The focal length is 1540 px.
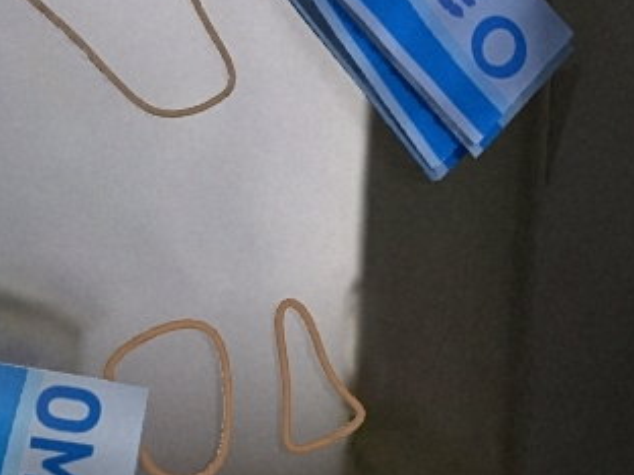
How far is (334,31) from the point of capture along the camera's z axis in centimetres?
29.1

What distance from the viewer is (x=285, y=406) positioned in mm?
295

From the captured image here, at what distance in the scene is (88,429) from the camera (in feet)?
0.82

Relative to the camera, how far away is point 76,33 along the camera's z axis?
28.3 cm

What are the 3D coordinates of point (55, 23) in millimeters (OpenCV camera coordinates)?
(-47, -39, 281)

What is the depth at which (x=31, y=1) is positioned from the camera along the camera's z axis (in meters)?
0.28

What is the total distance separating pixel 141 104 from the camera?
28.7 centimetres

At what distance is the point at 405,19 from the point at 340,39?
0.01 m

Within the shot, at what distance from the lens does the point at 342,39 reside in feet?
0.96

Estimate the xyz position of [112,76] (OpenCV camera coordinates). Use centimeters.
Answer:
(-3.8, -3.0, 28.5)

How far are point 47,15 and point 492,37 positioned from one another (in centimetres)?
8.5

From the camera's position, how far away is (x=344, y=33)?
0.29 m

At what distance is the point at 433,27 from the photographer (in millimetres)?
295

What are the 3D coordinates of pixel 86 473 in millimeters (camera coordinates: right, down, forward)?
(-37, 38, 248)
